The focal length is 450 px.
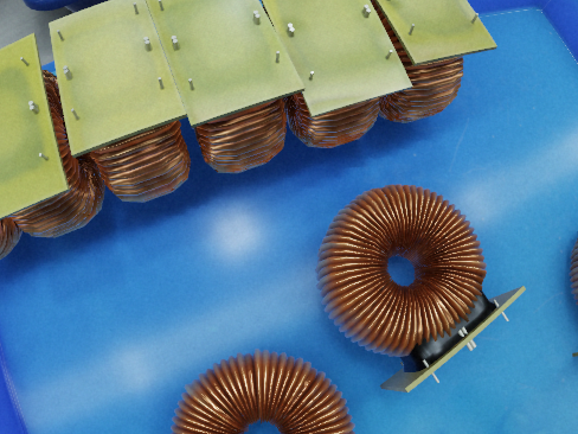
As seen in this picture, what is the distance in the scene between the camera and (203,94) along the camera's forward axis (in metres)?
0.108

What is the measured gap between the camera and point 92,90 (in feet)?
0.347

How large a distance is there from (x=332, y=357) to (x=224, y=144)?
0.078m

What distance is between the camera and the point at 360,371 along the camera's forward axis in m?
0.145

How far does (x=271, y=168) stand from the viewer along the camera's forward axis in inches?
6.46

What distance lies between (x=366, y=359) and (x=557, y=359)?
8.1 cm

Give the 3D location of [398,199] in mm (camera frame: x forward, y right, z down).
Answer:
(135, 34, -5)

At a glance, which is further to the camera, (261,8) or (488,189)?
(488,189)

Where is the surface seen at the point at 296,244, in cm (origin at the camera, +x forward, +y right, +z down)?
(15.6, 0.3, 1.0)

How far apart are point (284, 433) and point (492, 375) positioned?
0.268ft

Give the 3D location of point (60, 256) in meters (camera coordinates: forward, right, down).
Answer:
(0.149, -0.083, 0.014)

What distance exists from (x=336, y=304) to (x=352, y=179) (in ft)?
0.178

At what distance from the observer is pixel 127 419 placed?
13.4 cm

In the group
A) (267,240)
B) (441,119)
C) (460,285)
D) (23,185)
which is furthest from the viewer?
(441,119)

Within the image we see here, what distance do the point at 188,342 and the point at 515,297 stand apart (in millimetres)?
107

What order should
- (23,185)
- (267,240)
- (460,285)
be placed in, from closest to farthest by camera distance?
(23,185)
(460,285)
(267,240)

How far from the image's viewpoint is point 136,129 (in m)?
0.103

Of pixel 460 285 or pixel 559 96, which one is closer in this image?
pixel 460 285

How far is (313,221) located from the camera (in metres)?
0.159

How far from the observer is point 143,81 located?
10.8 cm

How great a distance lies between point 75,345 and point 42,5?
0.447 feet

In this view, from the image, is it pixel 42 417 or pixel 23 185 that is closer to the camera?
pixel 23 185

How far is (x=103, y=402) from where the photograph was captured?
0.443 ft
